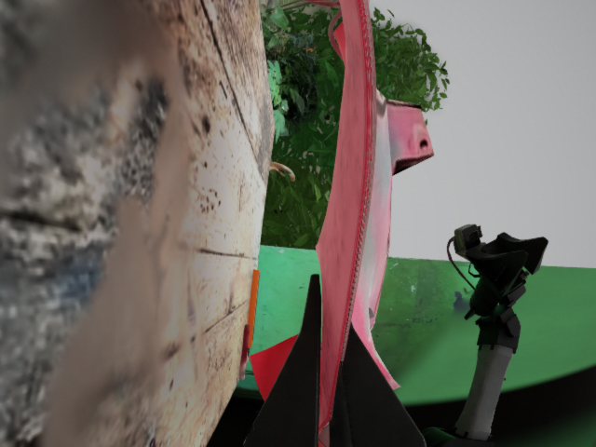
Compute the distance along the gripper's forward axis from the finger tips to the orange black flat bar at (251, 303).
21.4 centimetres

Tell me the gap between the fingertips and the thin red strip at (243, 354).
34.6 centimetres

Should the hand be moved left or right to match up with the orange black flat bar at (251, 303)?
Left

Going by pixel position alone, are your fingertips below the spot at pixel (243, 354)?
No

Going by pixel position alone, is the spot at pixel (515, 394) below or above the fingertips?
Below

